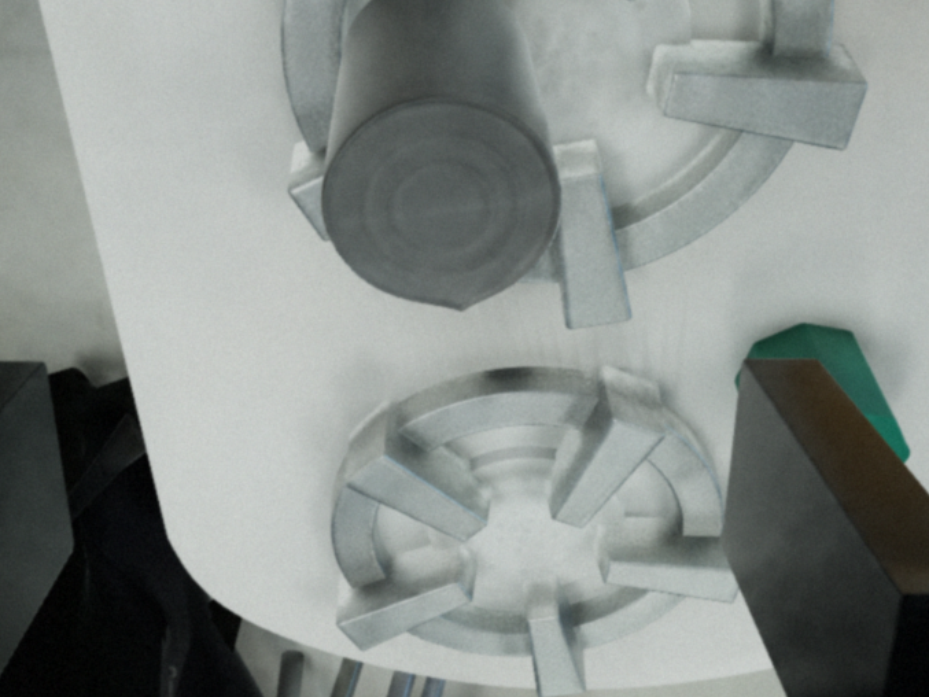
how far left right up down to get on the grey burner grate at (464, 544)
Right 1.0 cm, down 15.7 cm.

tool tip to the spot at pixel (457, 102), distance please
~8.4 cm.

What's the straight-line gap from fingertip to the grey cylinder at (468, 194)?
~8.7 cm.

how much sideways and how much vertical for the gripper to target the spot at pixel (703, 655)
Right 10.3 cm, down 22.4 cm.

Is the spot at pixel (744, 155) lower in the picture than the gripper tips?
No.

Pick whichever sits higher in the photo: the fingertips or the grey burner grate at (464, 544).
The fingertips.

